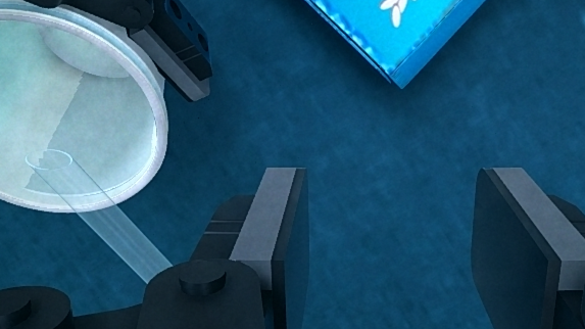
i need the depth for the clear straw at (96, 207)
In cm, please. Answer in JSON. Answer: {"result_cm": 20.0}
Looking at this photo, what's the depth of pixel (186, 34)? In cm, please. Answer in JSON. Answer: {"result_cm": 19.8}
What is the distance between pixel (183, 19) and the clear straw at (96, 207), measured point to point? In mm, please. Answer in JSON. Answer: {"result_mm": 65}
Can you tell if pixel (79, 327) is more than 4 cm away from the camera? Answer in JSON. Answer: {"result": true}
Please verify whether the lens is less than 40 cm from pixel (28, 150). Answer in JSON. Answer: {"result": true}
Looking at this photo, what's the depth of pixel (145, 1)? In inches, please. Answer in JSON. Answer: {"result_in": 7.1}
